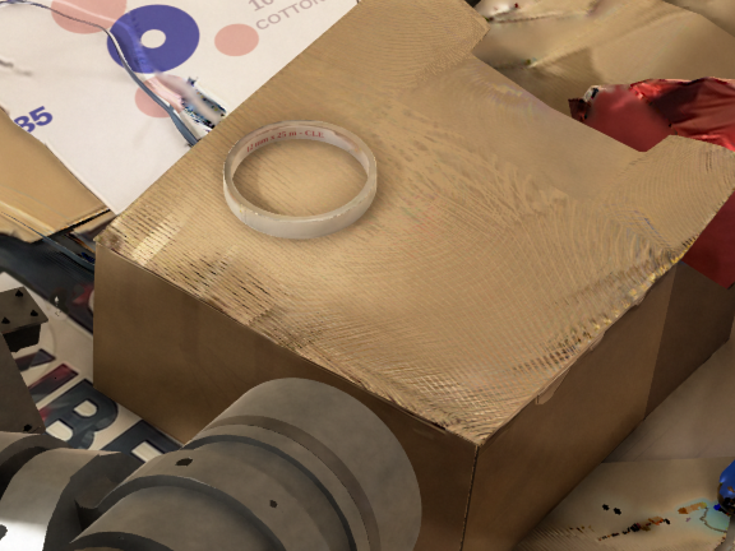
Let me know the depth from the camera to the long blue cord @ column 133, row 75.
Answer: About 7.2 feet from the camera.
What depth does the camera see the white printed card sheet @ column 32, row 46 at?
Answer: 7.2 feet.
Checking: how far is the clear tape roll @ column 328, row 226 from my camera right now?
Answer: Close to 6.4 feet.
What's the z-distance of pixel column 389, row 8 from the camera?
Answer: Its depth is about 6.8 feet.
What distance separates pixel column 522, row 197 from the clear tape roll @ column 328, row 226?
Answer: Around 0.4 feet.
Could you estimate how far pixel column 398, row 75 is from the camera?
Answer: Looks like 6.7 feet.
